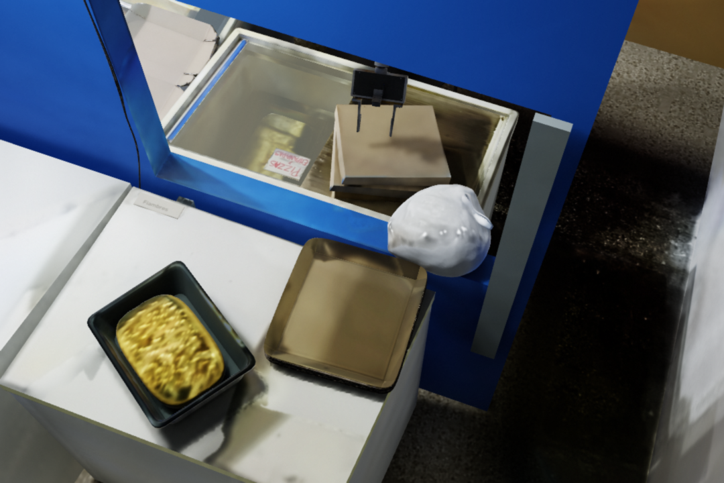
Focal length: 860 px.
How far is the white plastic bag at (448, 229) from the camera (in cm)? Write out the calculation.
Real size: about 28.3 cm
Edges: (399, 207), (489, 248)
Apparent size = sqrt((489 - 399)^2 + (248 - 207)^2) = 99 px
Distance = focal length * real size / apparent size = 860 * 28.3 / 99 = 245.8 cm
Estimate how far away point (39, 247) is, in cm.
247.2
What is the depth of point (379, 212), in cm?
265.1
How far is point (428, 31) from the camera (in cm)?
171.6
